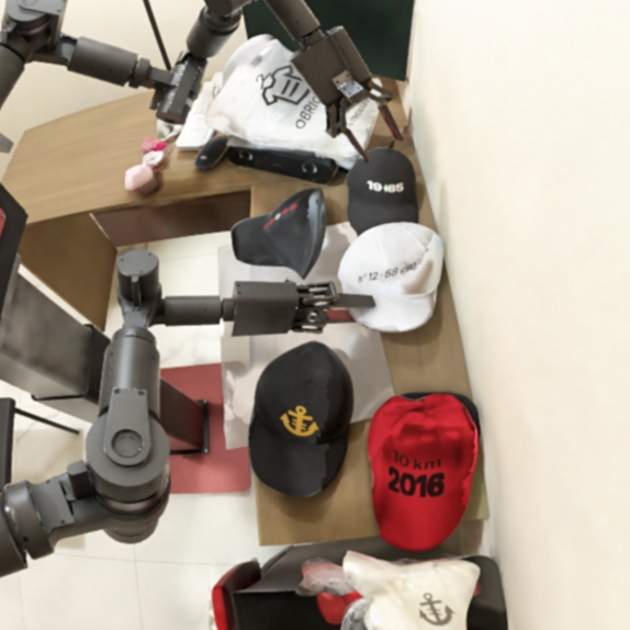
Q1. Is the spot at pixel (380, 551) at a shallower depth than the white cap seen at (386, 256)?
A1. No

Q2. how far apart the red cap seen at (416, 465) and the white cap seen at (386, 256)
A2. 0.35 m

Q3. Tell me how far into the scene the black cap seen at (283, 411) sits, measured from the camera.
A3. 0.61 m

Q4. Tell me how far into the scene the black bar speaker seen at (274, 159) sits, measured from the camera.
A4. 0.89 m

